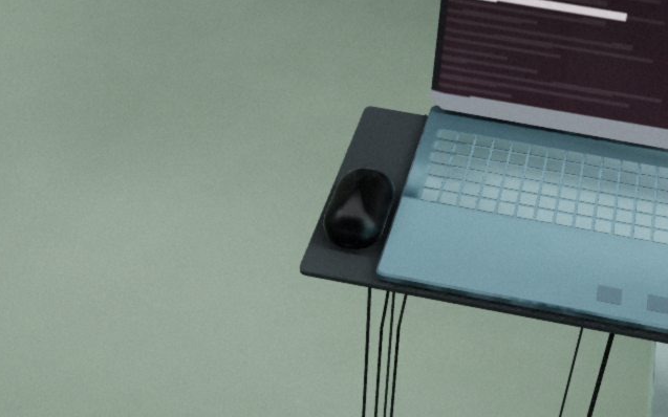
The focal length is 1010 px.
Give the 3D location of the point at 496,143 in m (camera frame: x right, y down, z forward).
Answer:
(0.166, -0.067, 1.026)

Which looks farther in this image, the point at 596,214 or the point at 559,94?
the point at 559,94

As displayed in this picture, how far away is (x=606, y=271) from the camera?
895mm

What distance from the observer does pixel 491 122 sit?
1051 mm

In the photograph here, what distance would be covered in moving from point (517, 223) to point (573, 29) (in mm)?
205

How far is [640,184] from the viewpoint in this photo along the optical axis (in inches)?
38.46

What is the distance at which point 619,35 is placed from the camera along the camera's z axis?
3.201 feet

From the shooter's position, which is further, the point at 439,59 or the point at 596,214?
the point at 439,59

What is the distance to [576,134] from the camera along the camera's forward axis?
1.035m

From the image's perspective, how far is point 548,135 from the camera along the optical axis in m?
1.034

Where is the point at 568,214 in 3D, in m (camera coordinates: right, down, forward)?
(0.225, 0.005, 0.950)

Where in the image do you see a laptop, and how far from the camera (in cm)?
[612, 113], 100.9 cm

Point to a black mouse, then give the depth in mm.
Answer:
[366, 213], 925 mm

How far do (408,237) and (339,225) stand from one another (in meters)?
0.065

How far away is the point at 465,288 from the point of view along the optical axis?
2.904 ft

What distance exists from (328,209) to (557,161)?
0.241 meters

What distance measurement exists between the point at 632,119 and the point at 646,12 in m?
0.110

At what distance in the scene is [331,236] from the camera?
93.1 cm
